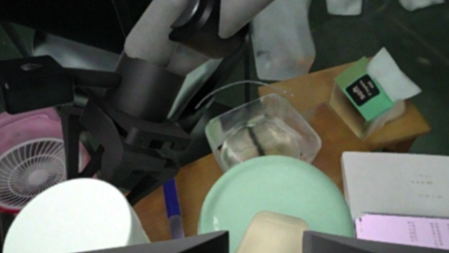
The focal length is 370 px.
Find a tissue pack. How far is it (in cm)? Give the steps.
Position in the image: (385, 86)
Opposite edges: (349, 67), (389, 113)
Apparent size = √((389 − 349)² + (113 − 67)²) = 61 px
Actual size ≈ 11.5 cm
Depth = focal length × actual size / apparent size = 370 × 11.5 / 61 = 69.8 cm
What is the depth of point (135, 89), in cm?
29.4
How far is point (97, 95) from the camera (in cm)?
30.3
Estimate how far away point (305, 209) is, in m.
0.140
